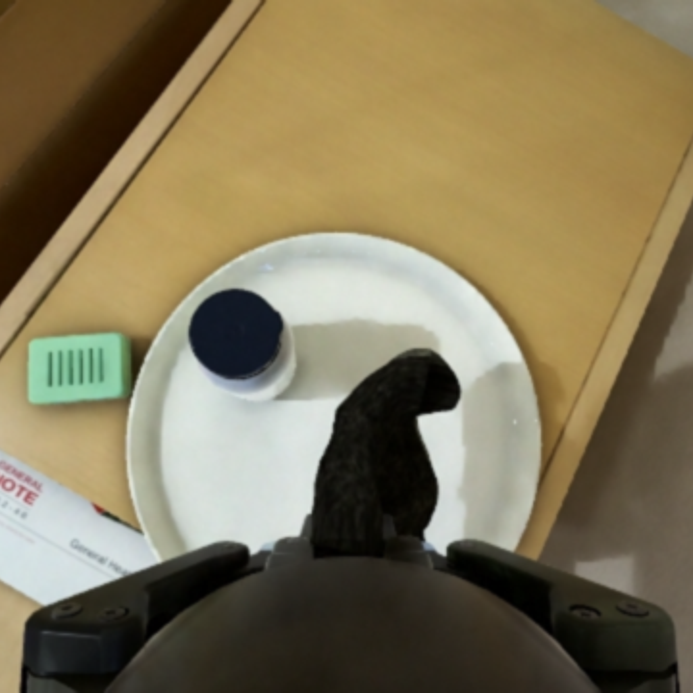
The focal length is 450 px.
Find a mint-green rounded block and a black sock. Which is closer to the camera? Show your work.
Mint-green rounded block: at (52, 372), depth ≈ 27.6 cm
Black sock: at (403, 389), depth ≈ 17.4 cm
Depths: 17.4 < 27.6
Closer to the camera: black sock
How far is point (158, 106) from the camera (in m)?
0.33
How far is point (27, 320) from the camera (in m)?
0.30
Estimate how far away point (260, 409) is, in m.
0.29
